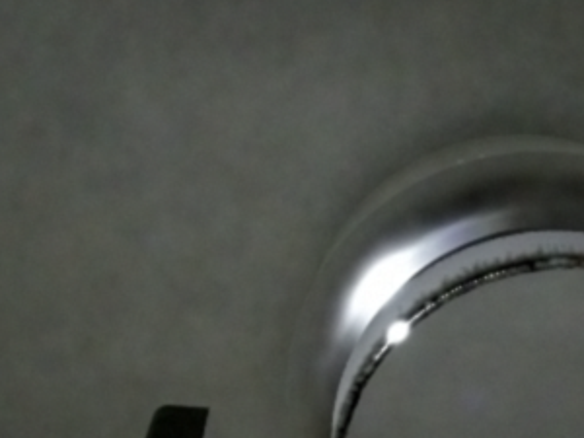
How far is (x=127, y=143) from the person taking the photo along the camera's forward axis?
0.220 metres

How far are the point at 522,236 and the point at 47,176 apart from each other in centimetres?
9.6

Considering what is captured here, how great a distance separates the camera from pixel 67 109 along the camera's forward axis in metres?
0.219

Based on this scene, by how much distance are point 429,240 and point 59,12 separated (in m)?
0.083

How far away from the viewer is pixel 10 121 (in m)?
0.220

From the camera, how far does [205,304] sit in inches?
8.93

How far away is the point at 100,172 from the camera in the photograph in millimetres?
222

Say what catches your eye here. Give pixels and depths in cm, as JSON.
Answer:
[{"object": "round silver container", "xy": [505, 374], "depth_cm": 15.9}]

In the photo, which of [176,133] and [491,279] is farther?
[176,133]

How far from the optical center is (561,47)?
0.211 m

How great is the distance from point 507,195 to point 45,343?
100mm

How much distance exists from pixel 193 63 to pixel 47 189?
0.118ft

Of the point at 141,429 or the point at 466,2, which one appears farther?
the point at 141,429

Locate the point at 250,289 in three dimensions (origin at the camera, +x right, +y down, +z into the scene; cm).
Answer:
(-0.8, 1.3, 22.6)

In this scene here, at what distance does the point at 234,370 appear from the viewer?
23.0 centimetres

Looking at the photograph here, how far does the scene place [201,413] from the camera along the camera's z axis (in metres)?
0.149

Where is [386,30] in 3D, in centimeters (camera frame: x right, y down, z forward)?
(1.7, -3.3, 21.2)

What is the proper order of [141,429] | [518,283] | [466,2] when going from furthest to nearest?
1. [141,429]
2. [466,2]
3. [518,283]
